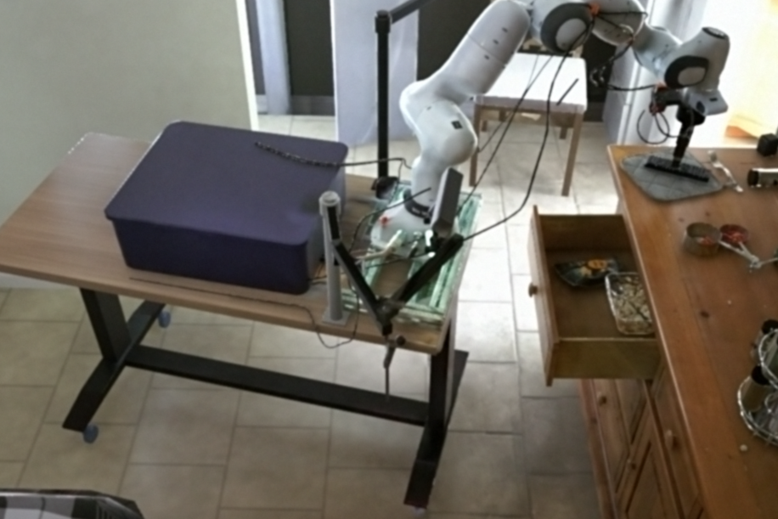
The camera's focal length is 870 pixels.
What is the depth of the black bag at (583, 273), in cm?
233.5
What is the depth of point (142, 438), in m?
2.751
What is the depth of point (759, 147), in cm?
237.5
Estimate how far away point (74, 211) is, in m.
2.342
